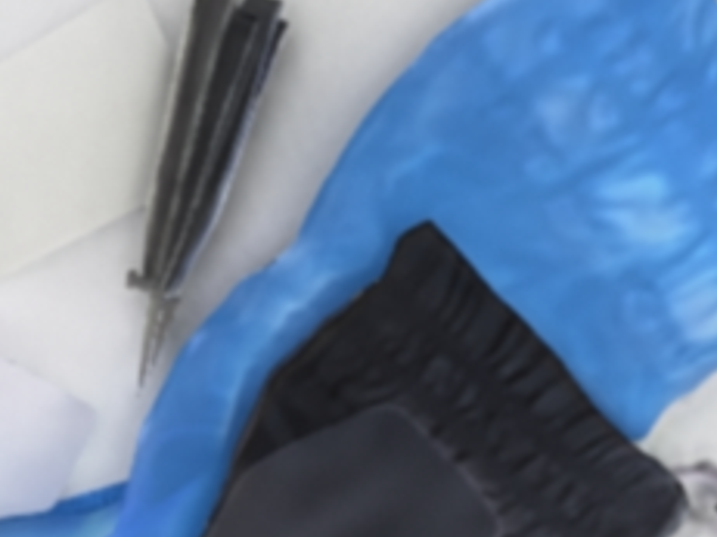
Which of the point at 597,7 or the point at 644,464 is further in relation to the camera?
the point at 644,464

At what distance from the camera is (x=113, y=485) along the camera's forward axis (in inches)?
9.04

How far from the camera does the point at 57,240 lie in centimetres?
21.5

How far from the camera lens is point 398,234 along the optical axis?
205 millimetres

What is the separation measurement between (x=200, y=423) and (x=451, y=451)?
7.0 cm

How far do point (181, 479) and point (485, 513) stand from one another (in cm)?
8.7

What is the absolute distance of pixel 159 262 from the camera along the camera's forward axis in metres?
0.20

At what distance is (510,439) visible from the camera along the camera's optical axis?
219mm

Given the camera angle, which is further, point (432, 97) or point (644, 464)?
point (644, 464)

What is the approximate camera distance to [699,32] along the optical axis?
205 mm

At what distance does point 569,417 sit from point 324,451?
6.5 centimetres

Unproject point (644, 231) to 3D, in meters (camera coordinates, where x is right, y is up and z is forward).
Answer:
(0.065, 0.008, 0.204)

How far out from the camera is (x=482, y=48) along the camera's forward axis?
19.8cm

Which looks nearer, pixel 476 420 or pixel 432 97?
pixel 432 97

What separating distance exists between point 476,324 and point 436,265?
19 mm

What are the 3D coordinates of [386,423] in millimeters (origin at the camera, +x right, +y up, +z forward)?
(7, -44, 216)

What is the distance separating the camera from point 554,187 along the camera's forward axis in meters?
0.20
